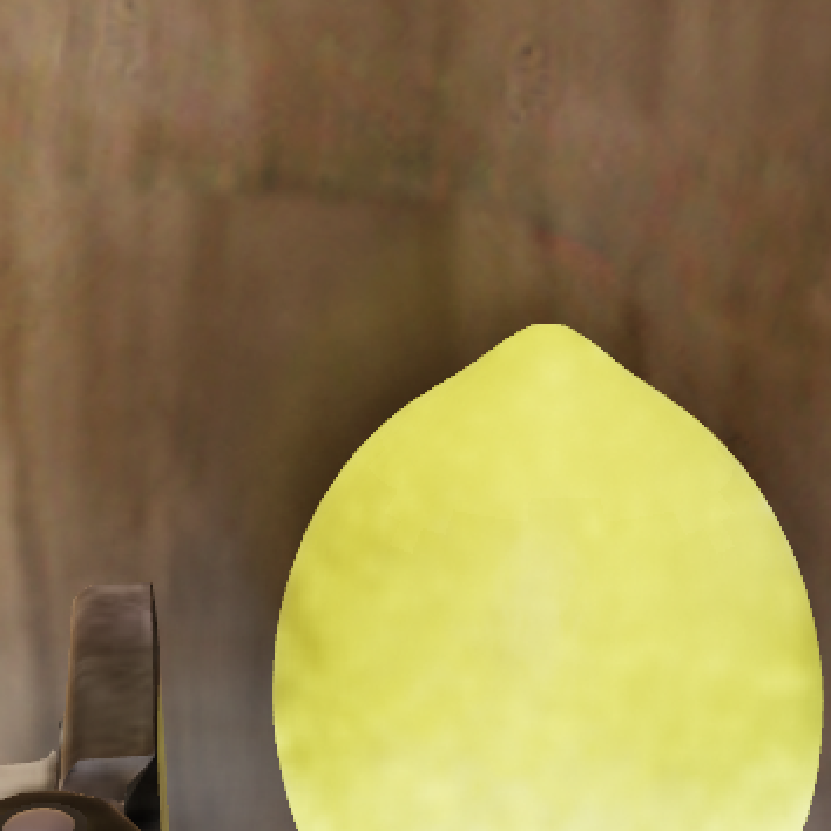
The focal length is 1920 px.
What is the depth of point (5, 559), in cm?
18.8
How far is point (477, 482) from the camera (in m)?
0.150
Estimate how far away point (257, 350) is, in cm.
18.2
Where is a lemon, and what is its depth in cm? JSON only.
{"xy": [517, 667], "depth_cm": 14.5}
